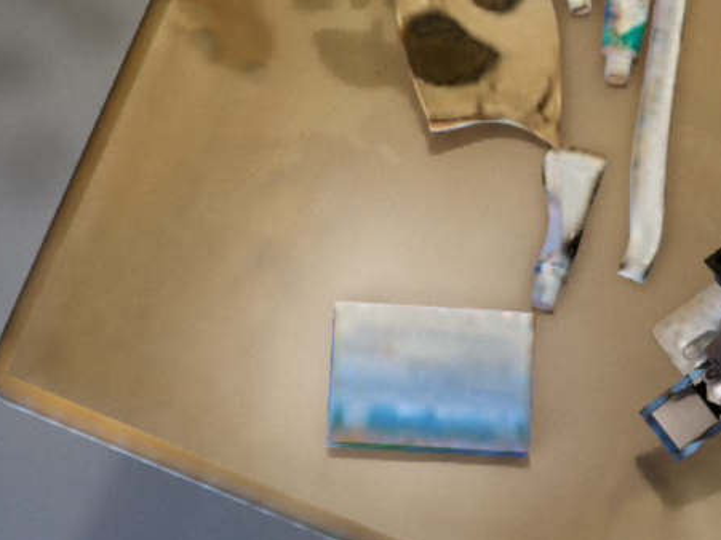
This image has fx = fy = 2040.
What distance is the short white tube at [573, 179] from the camera at? 110.7 centimetres.
the depth at the spot at pixel [497, 71]? 109.8 centimetres.
What's the depth to the spot at pixel [403, 408]? 106.1 centimetres.
From this vantage point, how far off is the spot at pixel [547, 128]? 110.1 centimetres.
Give me the depth of the spot at pixel [661, 58]. 111.5 centimetres.
How far does the spot at pixel [547, 128] sit from the short white tube at [573, 179]? 3.1 centimetres.
Could you estimate how far the spot at pixel [432, 88] is from the camera? 107.1 centimetres.
